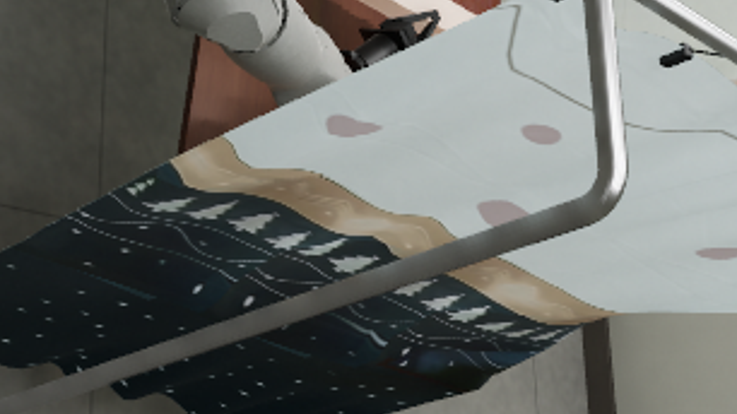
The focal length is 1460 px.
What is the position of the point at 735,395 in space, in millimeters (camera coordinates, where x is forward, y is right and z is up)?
(3288, 832, -429)

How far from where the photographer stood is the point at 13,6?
9.157 ft

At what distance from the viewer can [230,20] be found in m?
1.589

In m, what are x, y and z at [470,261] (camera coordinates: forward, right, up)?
(1.172, 0.082, -0.043)

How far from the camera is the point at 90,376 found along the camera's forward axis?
1566 millimetres

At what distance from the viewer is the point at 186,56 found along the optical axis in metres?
3.041

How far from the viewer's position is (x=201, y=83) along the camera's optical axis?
2074mm

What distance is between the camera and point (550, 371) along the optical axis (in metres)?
3.541

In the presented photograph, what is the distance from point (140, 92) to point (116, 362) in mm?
1471

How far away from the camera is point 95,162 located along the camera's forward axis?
111.12 inches

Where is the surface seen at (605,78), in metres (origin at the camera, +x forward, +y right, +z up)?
(1.091, 0.179, 0.097)

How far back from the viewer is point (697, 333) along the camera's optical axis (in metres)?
3.401

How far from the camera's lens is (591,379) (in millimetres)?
3605
